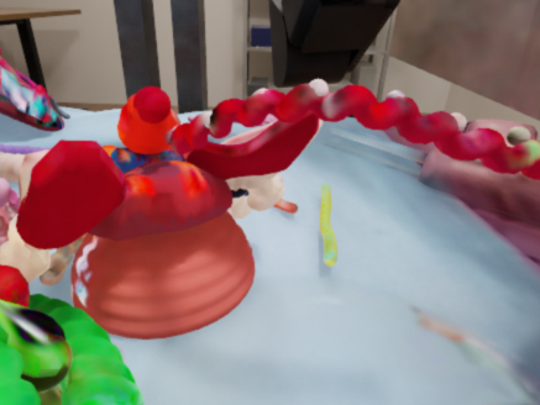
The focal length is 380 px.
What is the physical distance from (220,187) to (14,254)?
0.056 m

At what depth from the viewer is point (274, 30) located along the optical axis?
49.9 centimetres

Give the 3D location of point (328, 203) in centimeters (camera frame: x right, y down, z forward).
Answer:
(2.8, 0.0, 18.7)

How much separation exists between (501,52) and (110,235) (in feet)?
1.193

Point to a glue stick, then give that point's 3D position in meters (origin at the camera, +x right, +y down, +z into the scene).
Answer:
[391,148], at (0.078, -0.035, 0.246)

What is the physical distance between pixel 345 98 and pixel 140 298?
0.279 feet

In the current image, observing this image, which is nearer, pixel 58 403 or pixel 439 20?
pixel 58 403

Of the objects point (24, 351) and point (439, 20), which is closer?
point (24, 351)

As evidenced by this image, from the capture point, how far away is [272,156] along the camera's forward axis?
0.104 m

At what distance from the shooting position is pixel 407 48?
1.754ft

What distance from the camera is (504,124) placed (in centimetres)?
27.2

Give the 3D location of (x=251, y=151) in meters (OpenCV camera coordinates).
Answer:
(-0.005, -0.014, 0.100)

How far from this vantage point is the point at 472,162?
20.7 cm

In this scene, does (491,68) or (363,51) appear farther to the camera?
(363,51)

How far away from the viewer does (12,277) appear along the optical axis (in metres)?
0.084

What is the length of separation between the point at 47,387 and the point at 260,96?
70 mm

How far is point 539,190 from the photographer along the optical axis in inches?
7.40

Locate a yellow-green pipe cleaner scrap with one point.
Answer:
(330, 237)

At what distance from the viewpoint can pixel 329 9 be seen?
384 millimetres
